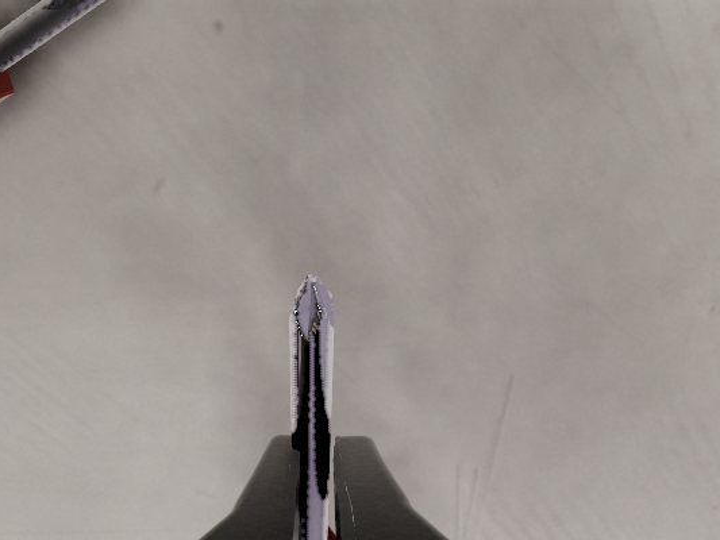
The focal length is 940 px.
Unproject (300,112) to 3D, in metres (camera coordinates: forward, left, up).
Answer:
(0.156, 0.010, 0.026)

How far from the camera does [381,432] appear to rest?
207 millimetres

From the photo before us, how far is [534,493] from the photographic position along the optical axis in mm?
221

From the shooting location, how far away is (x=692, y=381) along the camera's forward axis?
0.20 metres

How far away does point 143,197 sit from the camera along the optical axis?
166mm

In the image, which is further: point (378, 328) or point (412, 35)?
point (378, 328)

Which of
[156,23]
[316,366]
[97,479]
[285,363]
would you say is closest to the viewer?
[316,366]

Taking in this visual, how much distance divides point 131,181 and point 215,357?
4.4cm

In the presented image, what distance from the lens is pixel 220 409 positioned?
0.20 m

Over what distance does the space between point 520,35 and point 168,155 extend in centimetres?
6.2

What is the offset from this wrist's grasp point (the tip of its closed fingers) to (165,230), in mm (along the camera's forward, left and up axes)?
(24, 28, 34)

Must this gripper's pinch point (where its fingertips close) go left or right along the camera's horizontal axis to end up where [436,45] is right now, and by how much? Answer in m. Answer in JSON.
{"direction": "right", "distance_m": 0.020}

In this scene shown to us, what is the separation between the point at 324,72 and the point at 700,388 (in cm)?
10.8

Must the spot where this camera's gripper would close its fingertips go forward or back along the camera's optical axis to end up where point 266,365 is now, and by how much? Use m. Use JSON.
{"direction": "forward", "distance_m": 0.046}

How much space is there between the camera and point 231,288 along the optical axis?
0.18 metres

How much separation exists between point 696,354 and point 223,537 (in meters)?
0.12

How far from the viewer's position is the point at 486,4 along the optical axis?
14.5cm

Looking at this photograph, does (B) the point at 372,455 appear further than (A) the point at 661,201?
No

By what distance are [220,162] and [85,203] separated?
0.03m

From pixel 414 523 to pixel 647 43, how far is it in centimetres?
8.7

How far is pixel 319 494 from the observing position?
0.483ft

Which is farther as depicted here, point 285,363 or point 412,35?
point 285,363

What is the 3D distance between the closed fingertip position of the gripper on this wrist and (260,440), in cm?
6.3

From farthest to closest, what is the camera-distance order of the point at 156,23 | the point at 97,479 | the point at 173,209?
the point at 97,479, the point at 173,209, the point at 156,23

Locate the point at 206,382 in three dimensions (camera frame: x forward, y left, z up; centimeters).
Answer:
(19.6, 3.2, -2.3)

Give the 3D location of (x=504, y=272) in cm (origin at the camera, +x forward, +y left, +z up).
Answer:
(17.9, -2.7, 0.0)

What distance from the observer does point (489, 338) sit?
0.19 m
